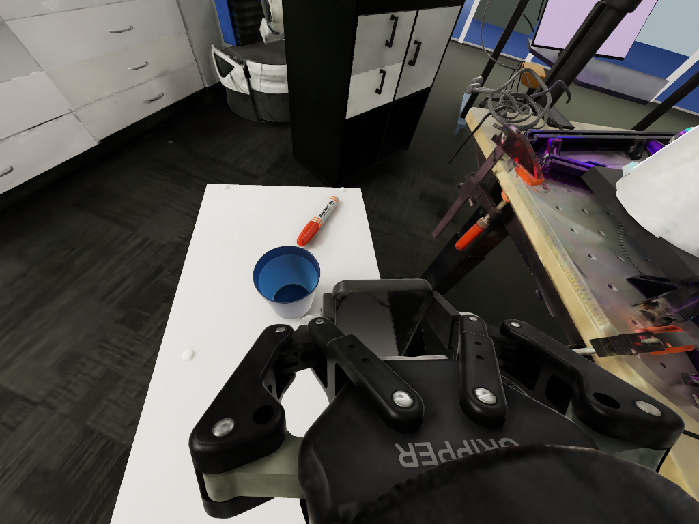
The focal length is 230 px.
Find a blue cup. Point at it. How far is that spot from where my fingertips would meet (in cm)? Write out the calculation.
Where the fingertips would meet: pixel (378, 301), depth ≈ 17.0 cm
Blue cup: pixel (275, 275), depth ≈ 31.4 cm
Ahead = object depth - fingertip depth = 31.4 - 17.0 = 14.4 cm
Right of the fingertips ≈ -12.2 cm
Down from the fingertips ≈ -0.9 cm
Straight-line distance = √(ahead² + right² + down²) = √(14.4² + (-12.2)² + (-0.9)²) = 18.9 cm
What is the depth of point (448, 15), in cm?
106.2
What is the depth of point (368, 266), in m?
0.388
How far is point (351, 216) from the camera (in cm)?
44.3
